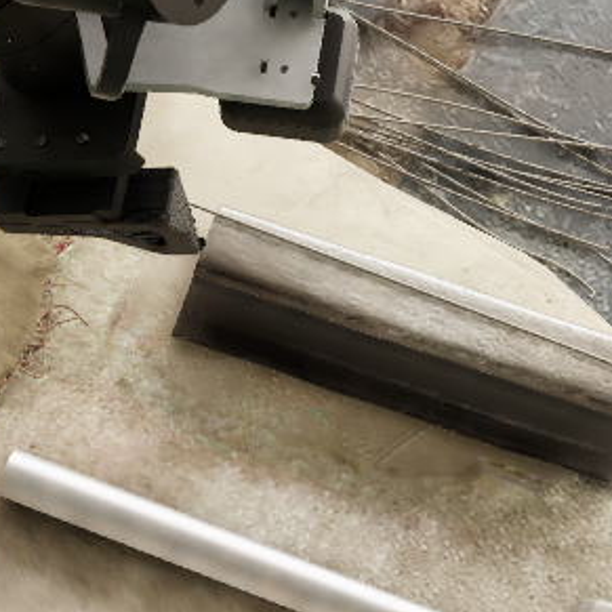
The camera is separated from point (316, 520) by 1151 mm.
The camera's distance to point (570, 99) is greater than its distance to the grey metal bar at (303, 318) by 198 mm.
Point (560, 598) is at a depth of 1147 mm.
